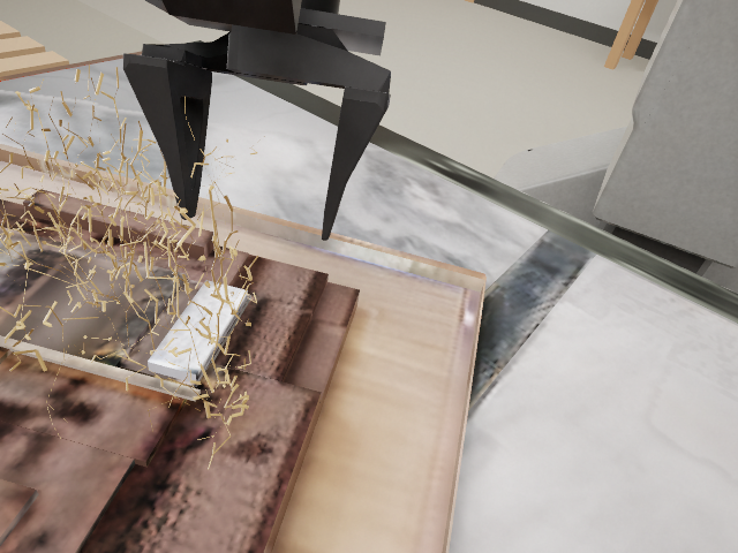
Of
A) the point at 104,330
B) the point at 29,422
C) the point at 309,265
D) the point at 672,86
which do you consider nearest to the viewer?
the point at 29,422

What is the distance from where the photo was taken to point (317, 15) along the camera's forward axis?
0.729 feet

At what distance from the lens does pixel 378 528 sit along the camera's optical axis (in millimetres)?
282

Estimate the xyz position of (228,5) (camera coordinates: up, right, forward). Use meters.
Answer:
(0.085, -0.044, 0.167)

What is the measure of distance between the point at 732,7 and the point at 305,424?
50.9 cm

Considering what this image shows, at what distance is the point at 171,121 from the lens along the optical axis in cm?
23.9

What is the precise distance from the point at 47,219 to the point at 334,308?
222 millimetres

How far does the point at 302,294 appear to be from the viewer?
374 mm

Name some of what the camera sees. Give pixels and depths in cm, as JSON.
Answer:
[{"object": "brown architectural model", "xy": [70, 421], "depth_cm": 26.8}]

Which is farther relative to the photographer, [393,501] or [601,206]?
[601,206]

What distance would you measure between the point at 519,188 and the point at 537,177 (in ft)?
0.118

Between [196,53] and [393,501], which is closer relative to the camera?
[196,53]

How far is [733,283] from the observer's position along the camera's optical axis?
764mm

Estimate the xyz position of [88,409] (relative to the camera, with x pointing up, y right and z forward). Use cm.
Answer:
(-6.8, -14.3, 27.4)

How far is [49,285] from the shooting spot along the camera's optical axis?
0.336 meters

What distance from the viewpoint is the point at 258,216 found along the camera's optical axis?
1.502 feet

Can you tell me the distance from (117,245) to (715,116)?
55.0 cm

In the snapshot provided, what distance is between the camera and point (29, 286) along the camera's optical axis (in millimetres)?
333
